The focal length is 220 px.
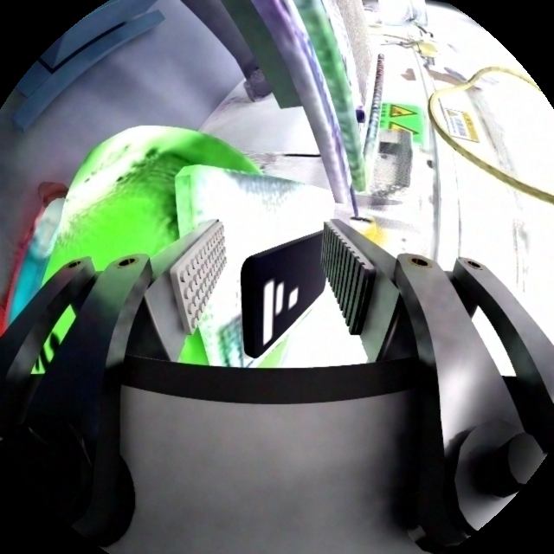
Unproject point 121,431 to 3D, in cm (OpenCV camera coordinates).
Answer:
(-1.6, 1.6, 1.5)

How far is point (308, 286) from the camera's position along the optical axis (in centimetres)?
21.8

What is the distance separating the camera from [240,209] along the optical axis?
0.390 ft

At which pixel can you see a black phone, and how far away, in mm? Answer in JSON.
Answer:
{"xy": [296, 266], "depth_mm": 181}

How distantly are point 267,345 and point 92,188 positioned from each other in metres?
0.178

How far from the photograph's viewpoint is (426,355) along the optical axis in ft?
0.071

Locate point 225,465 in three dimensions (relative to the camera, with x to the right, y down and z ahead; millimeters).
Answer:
(-4, 16, 14)

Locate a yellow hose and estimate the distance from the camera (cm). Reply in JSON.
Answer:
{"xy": [442, 133], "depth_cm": 21.6}

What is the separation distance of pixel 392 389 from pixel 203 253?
0.065 meters

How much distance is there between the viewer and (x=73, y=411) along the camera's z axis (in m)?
0.012

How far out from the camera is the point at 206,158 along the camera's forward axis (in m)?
0.149

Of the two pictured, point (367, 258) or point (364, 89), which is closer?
point (367, 258)

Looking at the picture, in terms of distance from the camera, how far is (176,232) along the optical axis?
110 millimetres

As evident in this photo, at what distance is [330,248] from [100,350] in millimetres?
84

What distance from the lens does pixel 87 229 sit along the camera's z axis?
4.21 inches

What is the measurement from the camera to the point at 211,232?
0.082 meters

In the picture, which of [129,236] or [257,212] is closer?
[129,236]

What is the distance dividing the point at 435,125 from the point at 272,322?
14.69 inches

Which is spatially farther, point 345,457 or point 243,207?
point 243,207
